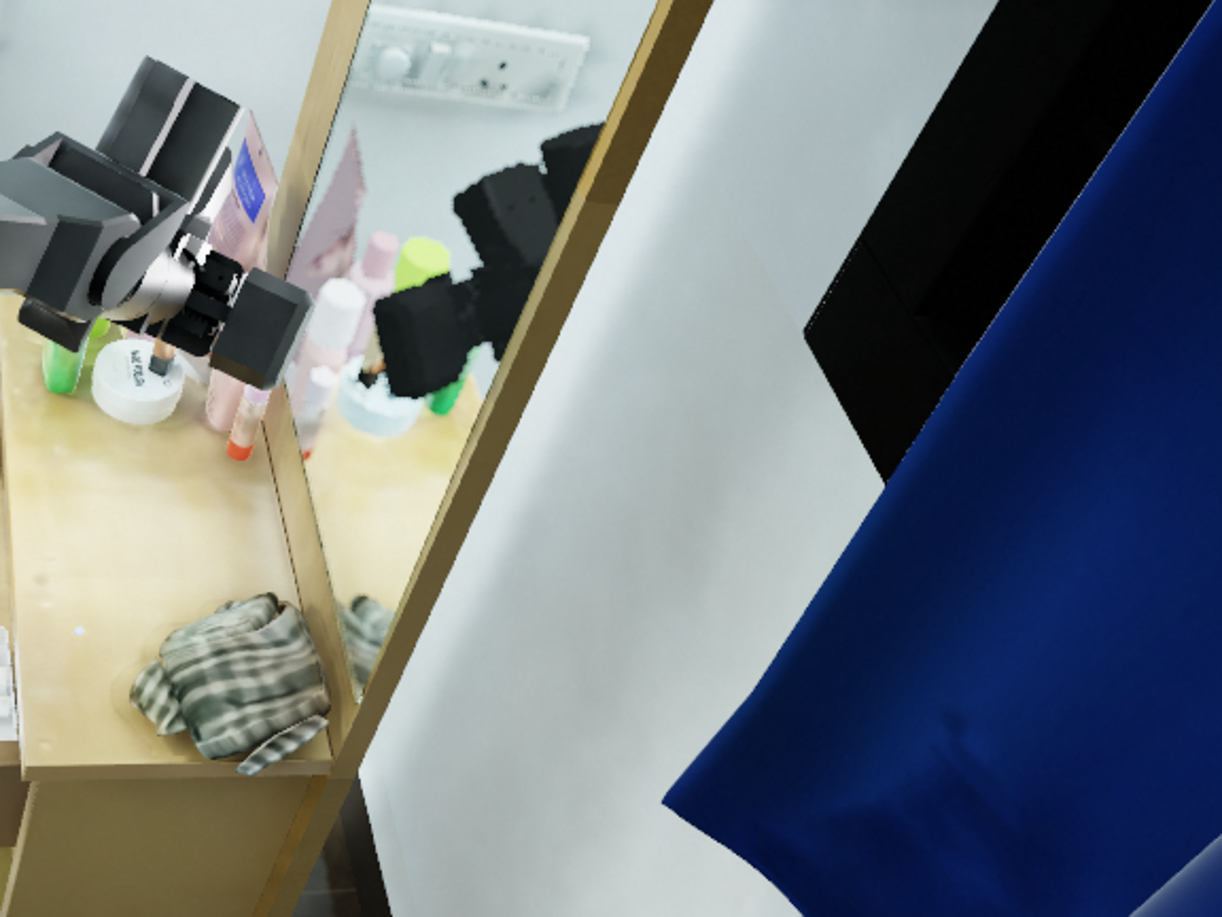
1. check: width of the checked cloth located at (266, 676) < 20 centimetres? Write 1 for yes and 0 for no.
1
